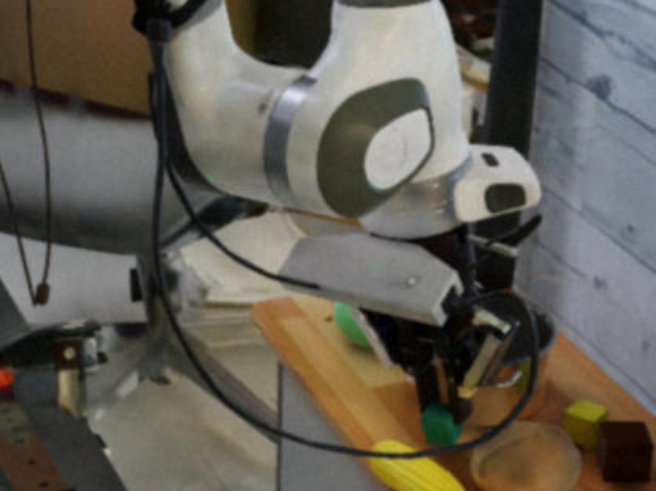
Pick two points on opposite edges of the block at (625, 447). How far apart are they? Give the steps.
Real span ≈ 4.7 cm
Edge pixels: (625, 421), (625, 482)
Span in the image = 482 - 421 = 61 px
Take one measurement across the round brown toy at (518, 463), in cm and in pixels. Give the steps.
Real span ≈ 8.1 cm
Edge pixels: (471, 463), (581, 463)
Span in the image = 581 - 471 = 110 px
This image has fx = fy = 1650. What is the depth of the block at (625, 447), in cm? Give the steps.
Distance = focal length · real span / span in the image = 1650 · 4.7 / 61 = 127.1 cm
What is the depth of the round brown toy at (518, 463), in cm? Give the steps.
Distance = focal length · real span / span in the image = 1650 · 8.1 / 110 = 121.5 cm
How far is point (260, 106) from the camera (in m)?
1.12
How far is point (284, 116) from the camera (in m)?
1.10
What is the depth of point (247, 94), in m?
1.13
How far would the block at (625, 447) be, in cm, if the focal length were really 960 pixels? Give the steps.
Distance = focal length · real span / span in the image = 960 · 4.7 / 61 = 74.0 cm
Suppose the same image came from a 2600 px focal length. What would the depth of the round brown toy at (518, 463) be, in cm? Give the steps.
Distance = focal length · real span / span in the image = 2600 · 8.1 / 110 = 191.5 cm
